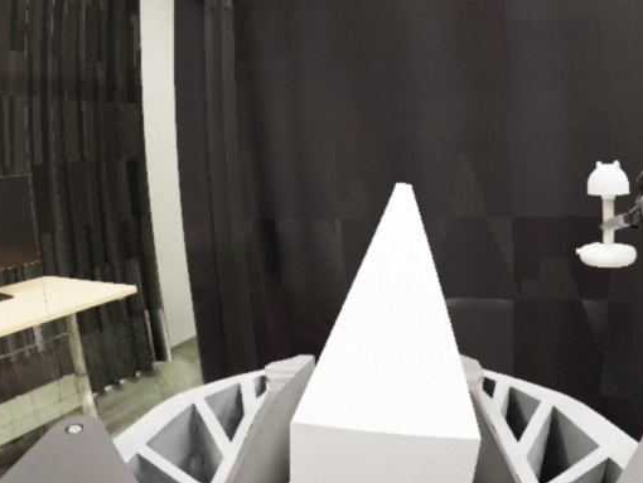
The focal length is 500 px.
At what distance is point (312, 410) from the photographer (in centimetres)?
6.1

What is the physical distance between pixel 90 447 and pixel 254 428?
0.087 feet

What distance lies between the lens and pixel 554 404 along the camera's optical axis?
0.074 m

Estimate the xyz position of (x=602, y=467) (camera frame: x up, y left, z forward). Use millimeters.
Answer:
(-33, -39, 57)

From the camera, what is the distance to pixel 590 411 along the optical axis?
0.229 feet

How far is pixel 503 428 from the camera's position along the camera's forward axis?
0.069 m

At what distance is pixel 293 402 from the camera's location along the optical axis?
0.097 metres

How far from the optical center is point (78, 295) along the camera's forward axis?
4.933 ft

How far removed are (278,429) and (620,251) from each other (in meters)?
0.954

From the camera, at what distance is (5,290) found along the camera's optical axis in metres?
1.610

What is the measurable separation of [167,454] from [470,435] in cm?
4.8

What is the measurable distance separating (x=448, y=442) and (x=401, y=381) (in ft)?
0.054

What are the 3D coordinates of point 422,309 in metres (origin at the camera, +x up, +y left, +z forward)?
(-0.015, -0.023, 0.109)

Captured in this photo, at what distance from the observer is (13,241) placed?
1542 mm
